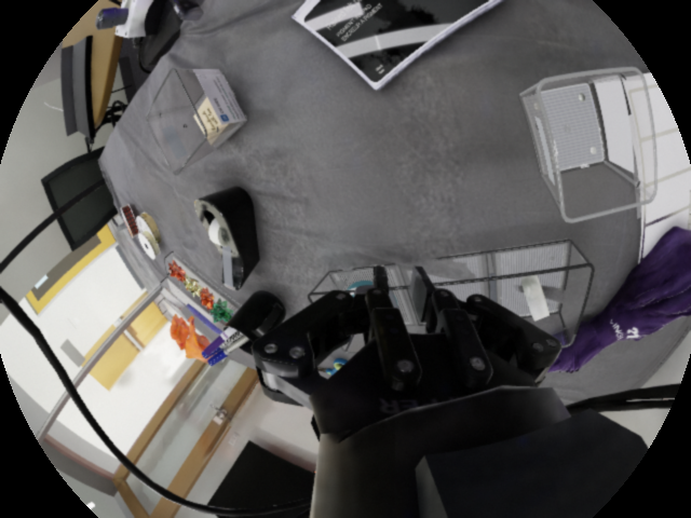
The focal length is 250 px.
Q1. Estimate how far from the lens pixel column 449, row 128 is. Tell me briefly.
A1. About 7.4 inches from the camera.

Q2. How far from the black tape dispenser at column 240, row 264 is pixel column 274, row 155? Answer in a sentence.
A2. It comes to 6.7 inches.

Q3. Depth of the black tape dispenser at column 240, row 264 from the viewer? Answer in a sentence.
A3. It's roughly 13.8 inches from the lens.

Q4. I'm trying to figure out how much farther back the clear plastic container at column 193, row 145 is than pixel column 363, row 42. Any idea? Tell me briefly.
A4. Roughly 4.4 inches.

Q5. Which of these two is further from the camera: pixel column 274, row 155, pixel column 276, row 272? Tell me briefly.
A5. Looks like pixel column 276, row 272.

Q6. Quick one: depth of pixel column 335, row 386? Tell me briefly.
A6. Around 2.8 inches.

